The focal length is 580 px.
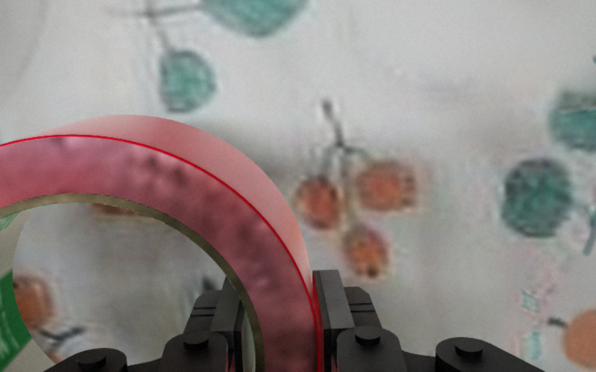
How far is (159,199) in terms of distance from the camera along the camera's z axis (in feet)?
0.397

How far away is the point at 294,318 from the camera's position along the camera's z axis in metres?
0.128

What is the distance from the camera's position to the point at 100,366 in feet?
0.344

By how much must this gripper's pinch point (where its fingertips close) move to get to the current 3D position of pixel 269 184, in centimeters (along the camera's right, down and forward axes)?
(-0.4, -3.4, 0.7)

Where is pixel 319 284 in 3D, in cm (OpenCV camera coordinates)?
(0.5, 2.4, 14.3)

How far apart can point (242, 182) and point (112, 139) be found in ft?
0.100

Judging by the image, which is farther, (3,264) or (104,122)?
(3,264)

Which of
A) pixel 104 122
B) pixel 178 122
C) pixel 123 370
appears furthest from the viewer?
pixel 178 122

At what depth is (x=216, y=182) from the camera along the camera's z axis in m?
0.121

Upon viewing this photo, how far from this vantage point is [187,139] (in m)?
0.141

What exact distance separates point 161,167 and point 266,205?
0.027 meters

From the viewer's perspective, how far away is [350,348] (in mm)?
110

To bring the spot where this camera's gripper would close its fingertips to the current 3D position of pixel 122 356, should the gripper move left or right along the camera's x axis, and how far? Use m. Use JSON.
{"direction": "left", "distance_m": 0.029}

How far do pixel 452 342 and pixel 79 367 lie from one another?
0.069m

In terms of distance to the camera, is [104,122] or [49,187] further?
[104,122]

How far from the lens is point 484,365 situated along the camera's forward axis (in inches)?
4.06

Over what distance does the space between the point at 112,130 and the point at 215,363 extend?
5.6 centimetres

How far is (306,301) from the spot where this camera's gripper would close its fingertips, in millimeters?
27

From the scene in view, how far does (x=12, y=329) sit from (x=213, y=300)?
0.067m

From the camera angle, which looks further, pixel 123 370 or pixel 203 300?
pixel 203 300

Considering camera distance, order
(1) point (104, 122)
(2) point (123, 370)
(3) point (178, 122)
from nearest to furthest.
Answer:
(2) point (123, 370) < (1) point (104, 122) < (3) point (178, 122)

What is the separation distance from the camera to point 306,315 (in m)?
0.128

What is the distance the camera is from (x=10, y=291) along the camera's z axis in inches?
6.70

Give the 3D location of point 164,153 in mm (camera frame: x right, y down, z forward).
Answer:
(-27, -7, 119)

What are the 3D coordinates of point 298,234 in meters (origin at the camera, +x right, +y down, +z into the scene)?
(0.000, 0.013, 0.157)
